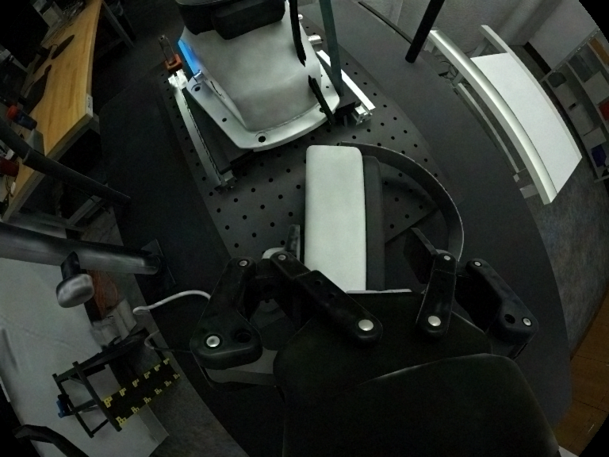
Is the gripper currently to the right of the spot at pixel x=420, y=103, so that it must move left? no
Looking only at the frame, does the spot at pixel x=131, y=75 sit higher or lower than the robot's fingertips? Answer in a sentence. In the frame, the spot at pixel x=131, y=75 appears higher than the robot's fingertips.
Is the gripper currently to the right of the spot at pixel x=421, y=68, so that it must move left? no
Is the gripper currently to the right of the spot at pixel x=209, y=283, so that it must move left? yes
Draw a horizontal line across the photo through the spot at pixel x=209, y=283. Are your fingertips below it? No.
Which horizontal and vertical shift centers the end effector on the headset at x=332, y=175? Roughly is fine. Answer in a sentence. You point straight at the headset at x=332, y=175 after moving 1 centimetre to the left and 2 centimetres up.
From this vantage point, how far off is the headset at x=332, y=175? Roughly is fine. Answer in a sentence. Seen from the camera, the headset at x=332, y=175 lies at a depth of 22 centimetres.
